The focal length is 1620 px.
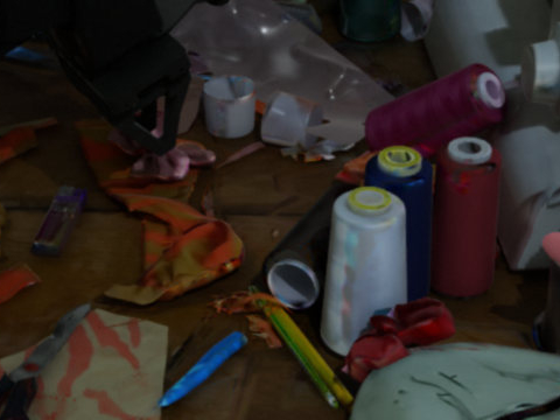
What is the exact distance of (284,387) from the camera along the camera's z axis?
41.97 inches

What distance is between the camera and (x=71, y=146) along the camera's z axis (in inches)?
52.31

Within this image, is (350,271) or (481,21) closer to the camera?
(350,271)

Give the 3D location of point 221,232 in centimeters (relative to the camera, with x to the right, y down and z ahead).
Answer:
(-4.3, 1.7, 119.1)

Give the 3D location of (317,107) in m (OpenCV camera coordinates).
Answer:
(0.031, -0.083, 1.313)

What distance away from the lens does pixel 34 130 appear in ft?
4.432

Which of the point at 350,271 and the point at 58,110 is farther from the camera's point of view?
the point at 58,110

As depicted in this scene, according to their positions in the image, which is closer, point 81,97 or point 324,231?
point 324,231

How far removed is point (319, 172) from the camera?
1297 mm

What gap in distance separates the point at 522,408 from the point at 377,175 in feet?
0.642

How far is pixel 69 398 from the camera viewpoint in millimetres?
1054

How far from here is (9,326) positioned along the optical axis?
1.122 m

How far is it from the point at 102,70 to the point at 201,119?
264 millimetres

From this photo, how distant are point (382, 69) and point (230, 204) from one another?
0.857 ft

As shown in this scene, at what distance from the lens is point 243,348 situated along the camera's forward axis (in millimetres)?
1102

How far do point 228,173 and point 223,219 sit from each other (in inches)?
2.70

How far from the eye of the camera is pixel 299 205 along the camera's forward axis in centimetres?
125.4
